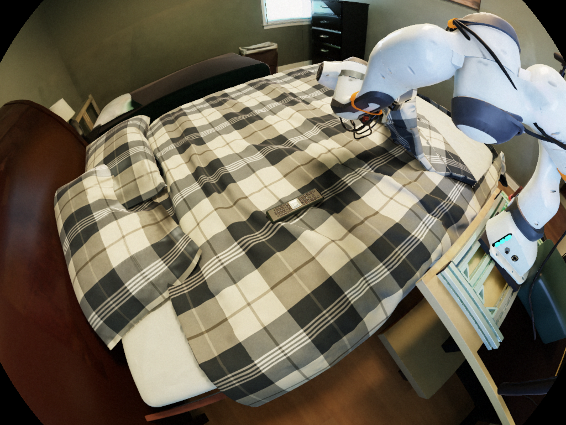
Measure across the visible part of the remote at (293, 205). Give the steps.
Actual size ≈ 18.6 cm
Edges: (268, 218), (320, 193)
Size in the image = sqrt((320 - 268)^2 + (218 - 193)^2) = 58 px
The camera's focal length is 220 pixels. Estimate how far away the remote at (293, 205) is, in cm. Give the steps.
Depth = focal length * actual size / size in the image = 220 * 18.6 / 58 = 70.6 cm
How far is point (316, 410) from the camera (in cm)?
77.3
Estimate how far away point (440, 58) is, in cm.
19.2
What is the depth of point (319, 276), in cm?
58.1
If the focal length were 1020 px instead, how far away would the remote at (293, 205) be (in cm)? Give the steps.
Depth = focal length * actual size / size in the image = 1020 * 18.6 / 58 = 327.1 cm
